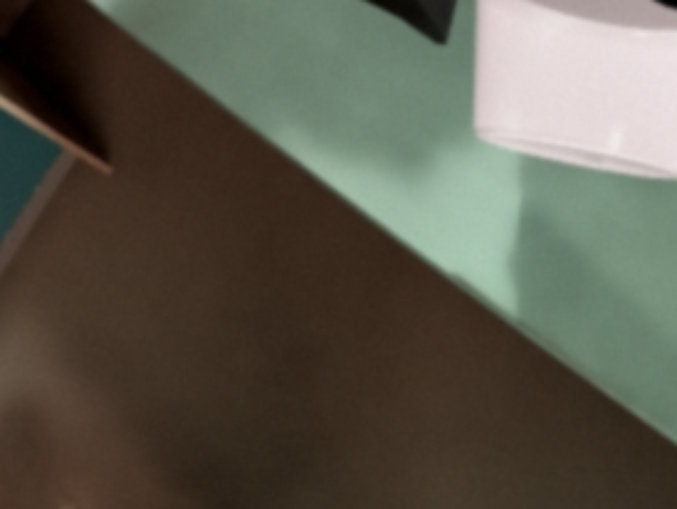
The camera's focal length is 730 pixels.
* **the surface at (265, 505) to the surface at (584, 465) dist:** 35.4 centimetres.
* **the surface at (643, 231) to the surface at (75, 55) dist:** 106.4 centimetres.
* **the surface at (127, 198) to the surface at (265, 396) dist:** 33.8 centimetres.
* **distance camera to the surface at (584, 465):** 68.2 centimetres.
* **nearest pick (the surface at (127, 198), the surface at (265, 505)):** The surface at (265, 505).
